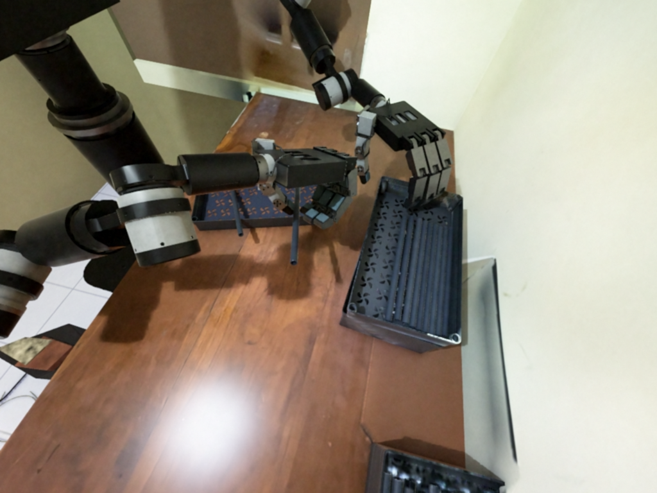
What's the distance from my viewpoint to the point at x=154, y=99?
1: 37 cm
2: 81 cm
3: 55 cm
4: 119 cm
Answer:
4
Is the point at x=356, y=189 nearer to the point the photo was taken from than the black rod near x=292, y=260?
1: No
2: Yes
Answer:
1
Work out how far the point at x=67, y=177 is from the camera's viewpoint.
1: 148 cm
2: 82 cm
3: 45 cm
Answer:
1
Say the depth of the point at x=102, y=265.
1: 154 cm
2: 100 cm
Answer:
2
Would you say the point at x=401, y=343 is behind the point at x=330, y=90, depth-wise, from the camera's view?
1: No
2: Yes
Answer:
1
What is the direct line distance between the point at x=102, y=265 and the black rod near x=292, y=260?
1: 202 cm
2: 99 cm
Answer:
2
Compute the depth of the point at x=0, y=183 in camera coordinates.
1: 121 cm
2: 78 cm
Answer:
1
